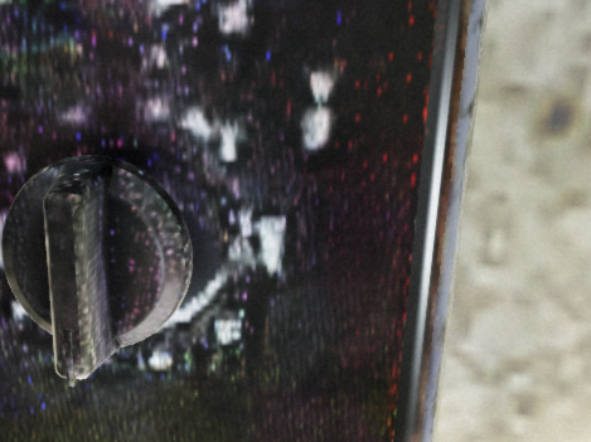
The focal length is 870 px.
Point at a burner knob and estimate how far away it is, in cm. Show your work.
Location: (136, 257)
Edge pixels: (39, 171), (148, 337)
Size in pixels = √((148 - 39)² + (337 - 171)²) = 199 px
Actual size ≈ 4.3 cm
Depth = focal length × actual size / size in pixels = 870 × 4.3 / 199 = 18.8 cm
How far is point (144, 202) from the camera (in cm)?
18.3
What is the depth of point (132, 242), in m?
0.184
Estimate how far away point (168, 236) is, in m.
0.185
